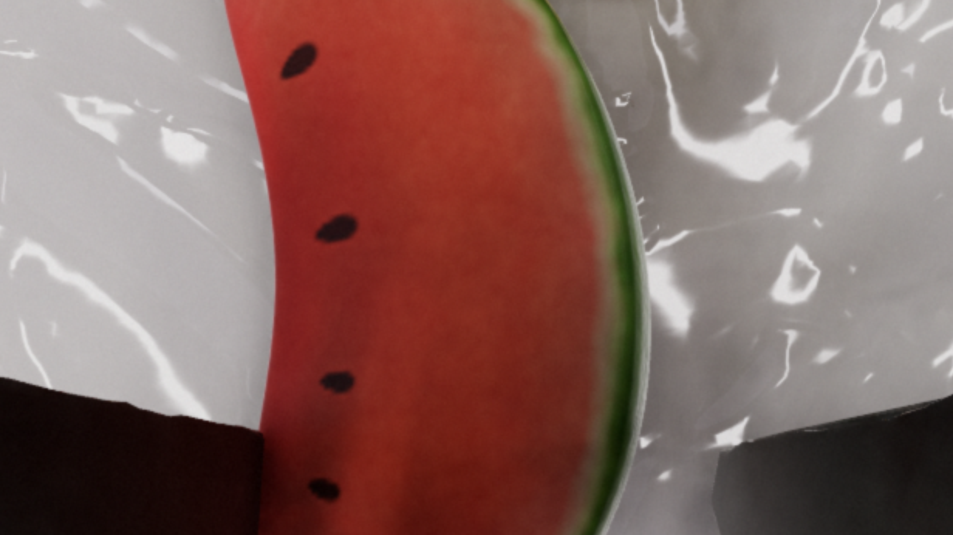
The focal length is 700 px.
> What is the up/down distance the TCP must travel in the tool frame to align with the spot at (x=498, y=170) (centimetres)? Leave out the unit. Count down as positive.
-3.9
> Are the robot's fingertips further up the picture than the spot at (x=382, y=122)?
no
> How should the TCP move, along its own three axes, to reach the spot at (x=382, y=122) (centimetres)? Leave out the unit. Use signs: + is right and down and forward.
-1.5, -4.3, 1.8
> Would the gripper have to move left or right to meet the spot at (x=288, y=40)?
left
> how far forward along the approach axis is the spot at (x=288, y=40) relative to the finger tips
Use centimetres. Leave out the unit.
3.2
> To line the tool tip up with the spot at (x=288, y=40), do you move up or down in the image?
up
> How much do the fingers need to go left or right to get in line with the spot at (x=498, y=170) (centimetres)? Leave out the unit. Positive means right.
0.3
